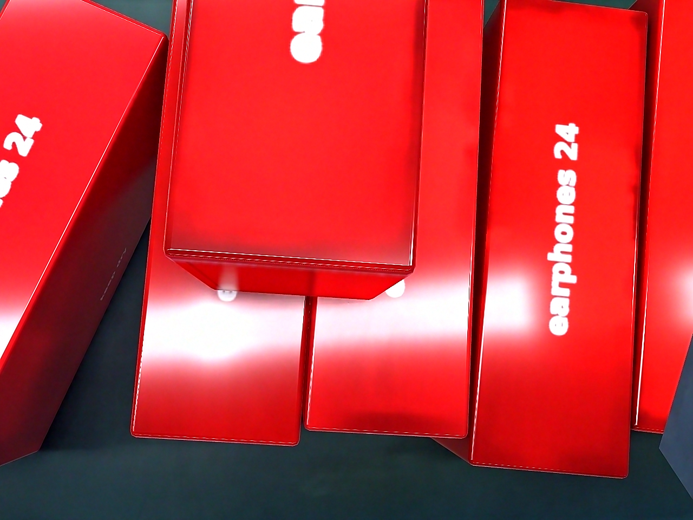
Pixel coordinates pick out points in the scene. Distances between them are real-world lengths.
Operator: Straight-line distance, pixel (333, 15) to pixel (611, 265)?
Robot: 104 mm
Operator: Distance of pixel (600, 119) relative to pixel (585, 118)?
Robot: It comes to 4 mm.
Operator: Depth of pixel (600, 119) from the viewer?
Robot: I'd say 188 mm.
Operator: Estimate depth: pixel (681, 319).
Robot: About 183 mm.
